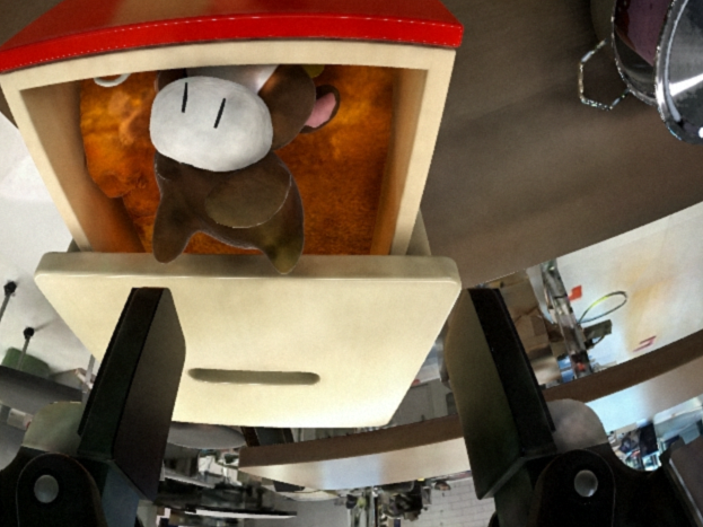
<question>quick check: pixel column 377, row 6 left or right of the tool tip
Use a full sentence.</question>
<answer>From the hand's current position, pixel column 377, row 6 is to the right.</answer>
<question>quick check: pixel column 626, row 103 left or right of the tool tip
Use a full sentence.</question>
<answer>From the hand's current position, pixel column 626, row 103 is to the right.</answer>
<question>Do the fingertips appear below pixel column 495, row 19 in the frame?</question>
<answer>Yes.</answer>
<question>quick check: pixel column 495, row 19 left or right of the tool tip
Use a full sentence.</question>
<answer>From the hand's current position, pixel column 495, row 19 is to the right.</answer>
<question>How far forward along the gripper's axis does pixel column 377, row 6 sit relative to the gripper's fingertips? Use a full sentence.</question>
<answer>The axial distance from the jaws to pixel column 377, row 6 is 3.4 cm.</answer>
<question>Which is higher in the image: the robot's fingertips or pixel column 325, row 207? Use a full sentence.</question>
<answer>Pixel column 325, row 207 is higher in the image.</answer>
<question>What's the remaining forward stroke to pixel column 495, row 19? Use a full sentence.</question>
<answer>The fingertips would draw even with pixel column 495, row 19 after a forward move of 12.7 cm.</answer>
